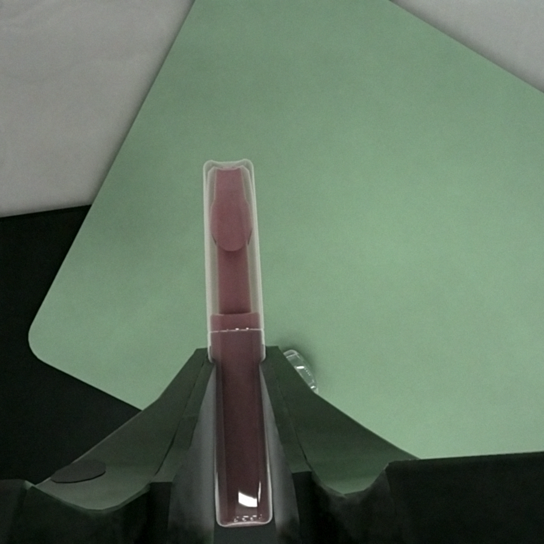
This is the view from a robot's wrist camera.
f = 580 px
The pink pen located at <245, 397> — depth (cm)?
12.7 centimeters
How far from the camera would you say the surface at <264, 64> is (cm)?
25.8 centimeters
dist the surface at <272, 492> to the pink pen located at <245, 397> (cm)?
2.2 centimeters
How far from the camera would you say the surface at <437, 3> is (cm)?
26.5 centimeters
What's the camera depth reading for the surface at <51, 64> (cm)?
25.8 centimeters
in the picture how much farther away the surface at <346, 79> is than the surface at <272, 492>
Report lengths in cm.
13.1 centimeters
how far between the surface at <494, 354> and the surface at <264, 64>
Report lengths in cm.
17.4 centimeters
